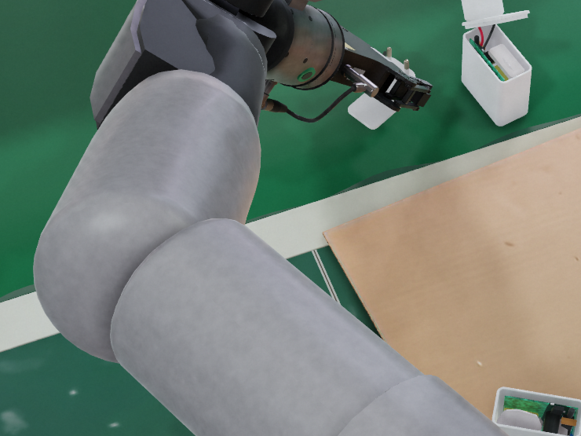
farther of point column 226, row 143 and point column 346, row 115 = point column 346, row 115
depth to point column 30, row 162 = 1.32 metres
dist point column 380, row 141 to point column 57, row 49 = 0.29 metres
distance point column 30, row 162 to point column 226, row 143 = 0.55 metres
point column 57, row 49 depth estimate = 1.38 metres
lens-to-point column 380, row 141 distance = 1.31 metres
